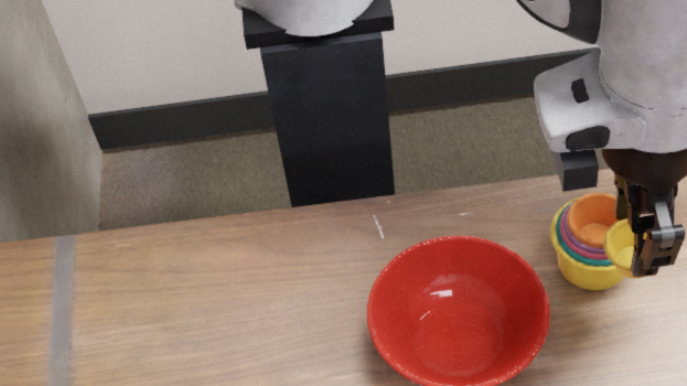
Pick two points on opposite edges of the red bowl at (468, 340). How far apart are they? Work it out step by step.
Real size ≈ 16.3 cm
Edge pixels: (367, 313), (550, 313)
Size in pixels = 550 − 367 = 183 px
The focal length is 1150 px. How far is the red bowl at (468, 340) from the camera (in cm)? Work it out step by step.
Distance = focal length × real size / size in pixels = 1150 × 16.3 / 183 = 102.4 cm
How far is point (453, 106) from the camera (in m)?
2.427
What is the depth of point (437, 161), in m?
2.344
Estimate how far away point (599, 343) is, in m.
1.061
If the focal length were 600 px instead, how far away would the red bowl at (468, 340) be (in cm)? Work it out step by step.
Distance = focal length × real size / size in pixels = 600 × 16.3 / 183 = 53.4 cm
